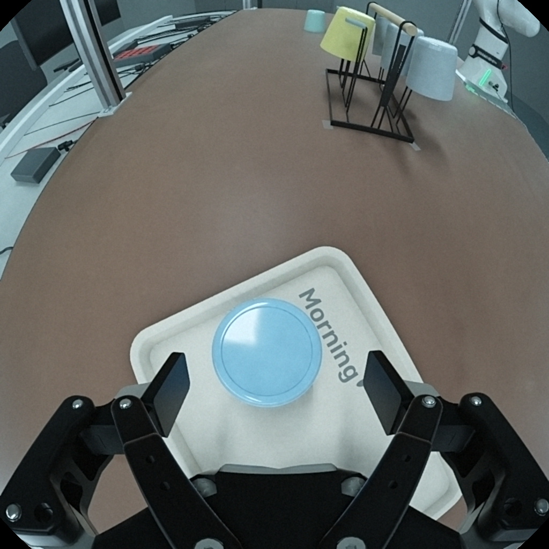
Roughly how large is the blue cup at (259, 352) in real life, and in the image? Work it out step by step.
True size ≈ 5.6 cm
Opposite edges: (211, 352), (322, 352)
Size in the image = 322 - 211 = 111 px
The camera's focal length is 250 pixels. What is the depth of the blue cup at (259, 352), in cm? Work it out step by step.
Depth = focal length * true size / size in the image = 250 * 5.6 / 111 = 12.6 cm
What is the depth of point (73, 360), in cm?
19.0
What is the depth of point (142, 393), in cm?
8.0
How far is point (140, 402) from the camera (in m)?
0.07
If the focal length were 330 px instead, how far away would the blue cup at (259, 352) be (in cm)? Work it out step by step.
Depth = focal length * true size / size in the image = 330 * 5.6 / 111 = 16.6 cm
